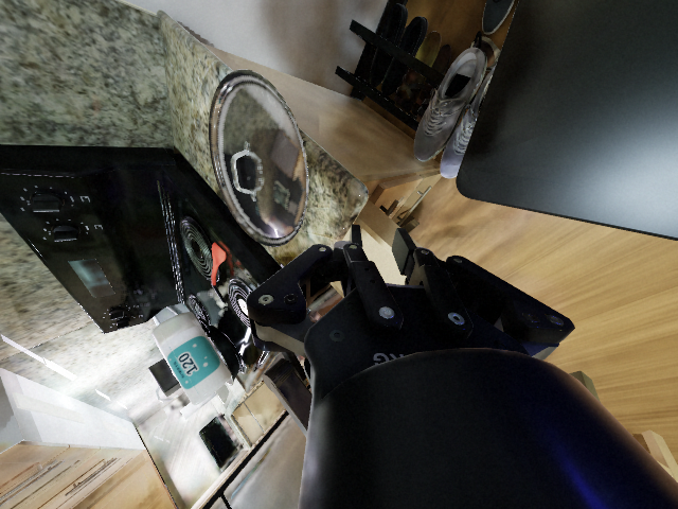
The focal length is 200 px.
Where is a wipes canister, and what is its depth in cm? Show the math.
Location: (189, 367)
Opposite edges: (167, 319), (213, 392)
Size in pixels = √((213 − 167)² + (392 − 319)²) = 86 px
Physical size ≈ 27.2 cm
Distance from the camera = focal length × physical size / size in pixels = 200 × 27.2 / 86 = 63.3 cm
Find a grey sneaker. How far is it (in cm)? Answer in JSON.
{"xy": [460, 86], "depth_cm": 57.3}
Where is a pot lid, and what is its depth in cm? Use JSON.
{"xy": [256, 159], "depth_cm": 38.0}
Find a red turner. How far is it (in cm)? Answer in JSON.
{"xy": [217, 260], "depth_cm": 52.3}
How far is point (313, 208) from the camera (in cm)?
36.4
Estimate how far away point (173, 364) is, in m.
0.632
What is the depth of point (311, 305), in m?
0.470
